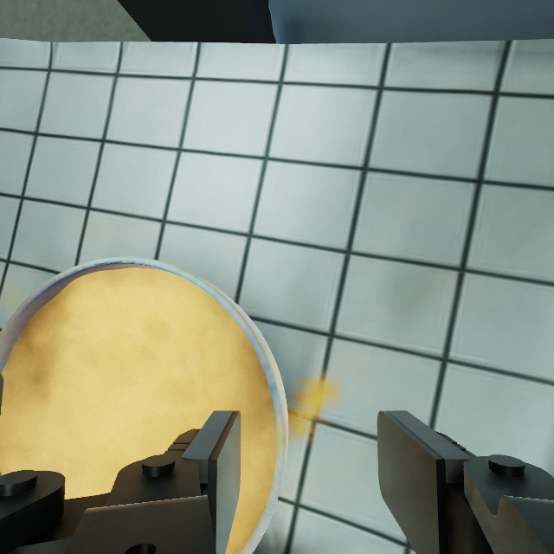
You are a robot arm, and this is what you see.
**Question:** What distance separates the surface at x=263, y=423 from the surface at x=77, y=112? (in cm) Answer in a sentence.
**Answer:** The distance from the surface at x=263, y=423 to the surface at x=77, y=112 is 20.1 cm.

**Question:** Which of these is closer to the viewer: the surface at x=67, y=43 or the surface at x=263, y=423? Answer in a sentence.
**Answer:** Measured from the camera, the closer of the surface at x=67, y=43 and the surface at x=263, y=423 is the surface at x=263, y=423.

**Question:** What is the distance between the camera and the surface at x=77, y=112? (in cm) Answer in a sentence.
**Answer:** The camera is separated from the surface at x=77, y=112 by 21.9 cm.

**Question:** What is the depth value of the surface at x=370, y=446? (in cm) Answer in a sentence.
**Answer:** In this image, the depth of the surface at x=370, y=446 is roughly 16.5 cm.

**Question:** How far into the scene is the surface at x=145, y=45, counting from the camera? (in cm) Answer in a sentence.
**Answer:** From where the picture was taken, the surface at x=145, y=45 is about 21.0 cm away.

